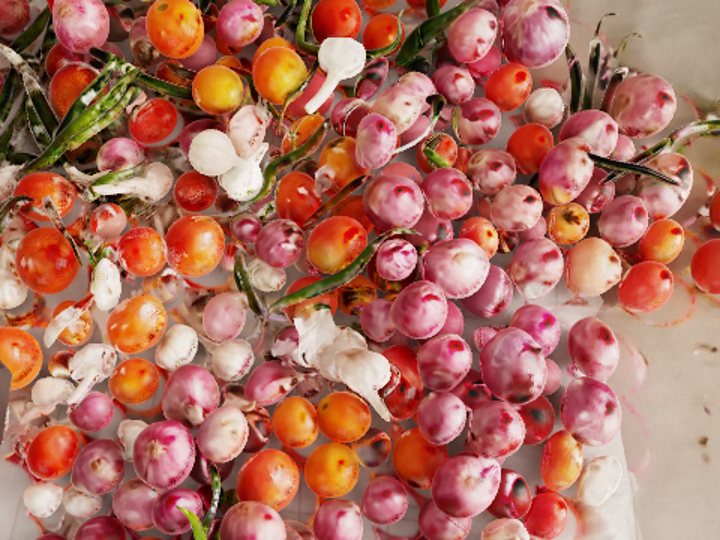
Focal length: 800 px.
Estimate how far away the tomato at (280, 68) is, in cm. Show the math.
True size: about 4.4 cm
Endpoints: (259, 93), (295, 52)
Size in the image = sqrt((295 - 259)^2 + (93 - 52)^2) = 55 px
Depth = focal length * true size / size in the image = 800 * 4.4 / 55 = 64.0 cm
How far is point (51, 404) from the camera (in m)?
0.626
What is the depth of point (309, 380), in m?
0.644
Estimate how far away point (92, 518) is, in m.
0.619
